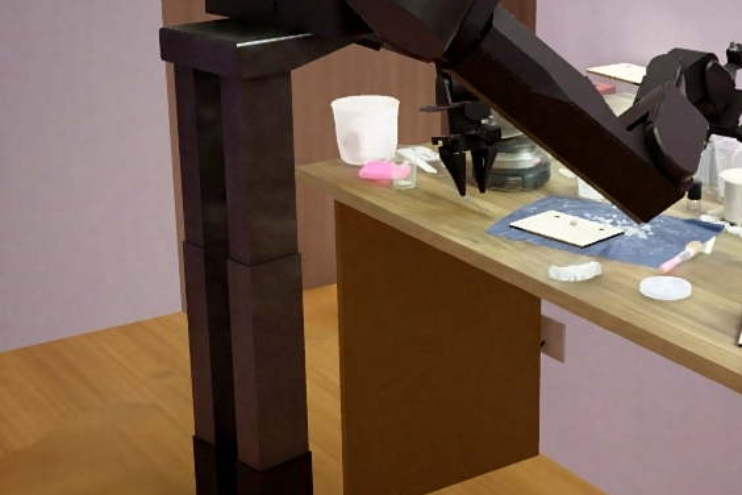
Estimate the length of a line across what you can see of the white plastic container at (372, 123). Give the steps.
Real size ≈ 10.9 cm
Edges: (336, 130), (396, 130)
Size in pixels = 396 − 336 = 60 px
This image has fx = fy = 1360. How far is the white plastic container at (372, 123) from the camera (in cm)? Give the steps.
Depth = focal length × real size ÷ size in pixels = 1360 × 10.9 ÷ 60 = 247.1 cm
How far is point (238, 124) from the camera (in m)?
1.546
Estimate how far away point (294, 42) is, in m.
1.556
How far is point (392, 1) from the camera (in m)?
1.440
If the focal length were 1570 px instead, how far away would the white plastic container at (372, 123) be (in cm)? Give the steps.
Depth = focal length × real size ÷ size in pixels = 1570 × 10.9 ÷ 60 = 285.2 cm
